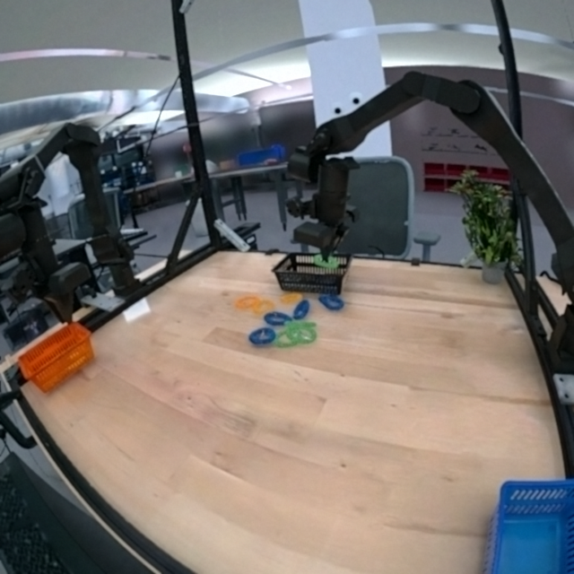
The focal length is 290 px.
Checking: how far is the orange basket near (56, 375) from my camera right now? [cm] 38.2 centimeters
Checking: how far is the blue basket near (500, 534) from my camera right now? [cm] 11.1 centimeters
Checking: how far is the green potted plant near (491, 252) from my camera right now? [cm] 47.8 centimeters
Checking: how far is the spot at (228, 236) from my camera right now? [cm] 90.4 centimeters
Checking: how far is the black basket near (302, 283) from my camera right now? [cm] 58.4 centimeters
